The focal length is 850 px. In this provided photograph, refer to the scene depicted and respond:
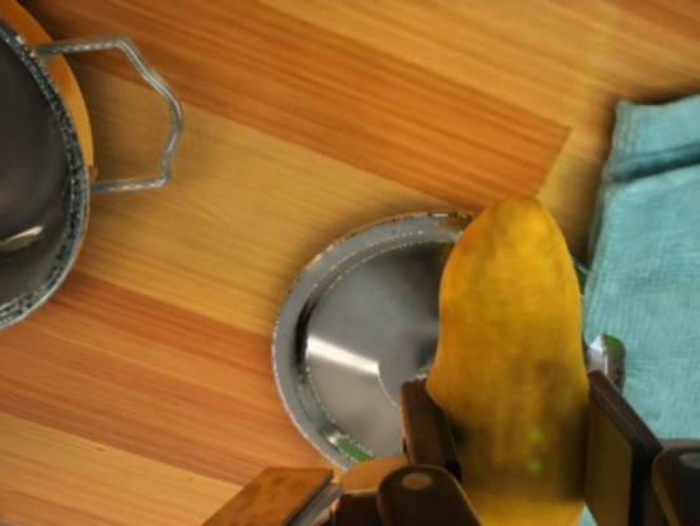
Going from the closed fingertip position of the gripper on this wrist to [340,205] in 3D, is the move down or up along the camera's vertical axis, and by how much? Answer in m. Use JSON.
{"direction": "up", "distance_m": 0.046}

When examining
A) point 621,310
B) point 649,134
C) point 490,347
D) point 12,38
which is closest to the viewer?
point 490,347

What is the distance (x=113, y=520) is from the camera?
0.947 ft

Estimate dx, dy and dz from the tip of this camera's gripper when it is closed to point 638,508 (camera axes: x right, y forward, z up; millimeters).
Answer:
(15, -36, -8)

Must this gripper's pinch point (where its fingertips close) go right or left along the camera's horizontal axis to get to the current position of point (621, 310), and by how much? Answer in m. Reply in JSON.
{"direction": "right", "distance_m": 0.041}

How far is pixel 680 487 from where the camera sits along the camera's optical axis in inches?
4.60

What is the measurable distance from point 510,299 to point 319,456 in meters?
0.158

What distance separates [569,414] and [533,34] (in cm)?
9.7

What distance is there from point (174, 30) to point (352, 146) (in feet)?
0.170

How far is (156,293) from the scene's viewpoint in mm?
243

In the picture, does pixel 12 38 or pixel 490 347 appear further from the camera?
pixel 12 38

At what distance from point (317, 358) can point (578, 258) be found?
7.9 centimetres

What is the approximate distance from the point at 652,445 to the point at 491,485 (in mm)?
32

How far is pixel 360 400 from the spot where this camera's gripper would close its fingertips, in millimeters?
86

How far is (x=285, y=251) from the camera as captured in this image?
23.4cm

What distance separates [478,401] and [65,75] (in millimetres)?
123

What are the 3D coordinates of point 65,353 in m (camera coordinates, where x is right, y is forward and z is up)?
(-0.085, 0.255, -0.027)

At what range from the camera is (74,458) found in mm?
276

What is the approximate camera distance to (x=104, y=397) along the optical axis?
26.3 cm

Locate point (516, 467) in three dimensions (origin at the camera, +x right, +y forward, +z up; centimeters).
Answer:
(2.9, 14.9, -3.6)

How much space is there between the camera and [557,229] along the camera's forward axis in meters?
0.127

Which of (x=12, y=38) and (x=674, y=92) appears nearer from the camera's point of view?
(x=12, y=38)

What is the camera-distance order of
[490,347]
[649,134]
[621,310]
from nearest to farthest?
1. [490,347]
2. [649,134]
3. [621,310]

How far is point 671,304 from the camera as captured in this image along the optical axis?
222mm

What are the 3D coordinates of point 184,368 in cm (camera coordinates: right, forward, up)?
(-5.0, 25.6, -3.2)

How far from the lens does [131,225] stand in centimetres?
23.2
